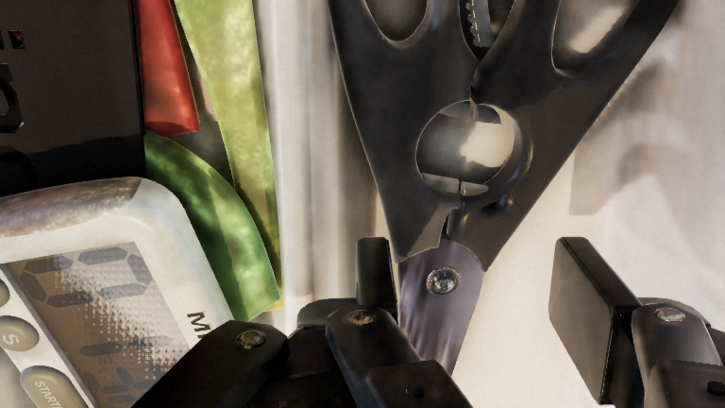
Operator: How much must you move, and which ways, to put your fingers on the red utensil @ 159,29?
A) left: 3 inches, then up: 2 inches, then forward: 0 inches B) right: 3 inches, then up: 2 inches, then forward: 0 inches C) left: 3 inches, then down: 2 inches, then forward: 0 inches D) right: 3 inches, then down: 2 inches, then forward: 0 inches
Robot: A
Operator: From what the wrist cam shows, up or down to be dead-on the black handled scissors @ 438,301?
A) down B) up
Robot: A
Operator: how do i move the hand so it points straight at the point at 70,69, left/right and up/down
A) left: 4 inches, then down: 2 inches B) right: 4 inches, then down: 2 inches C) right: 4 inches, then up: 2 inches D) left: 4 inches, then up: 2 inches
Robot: D
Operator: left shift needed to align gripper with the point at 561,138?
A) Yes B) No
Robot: B
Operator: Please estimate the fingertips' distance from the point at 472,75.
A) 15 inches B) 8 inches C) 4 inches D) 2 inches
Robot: D
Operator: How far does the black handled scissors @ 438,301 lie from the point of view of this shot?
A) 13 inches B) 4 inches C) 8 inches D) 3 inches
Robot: C
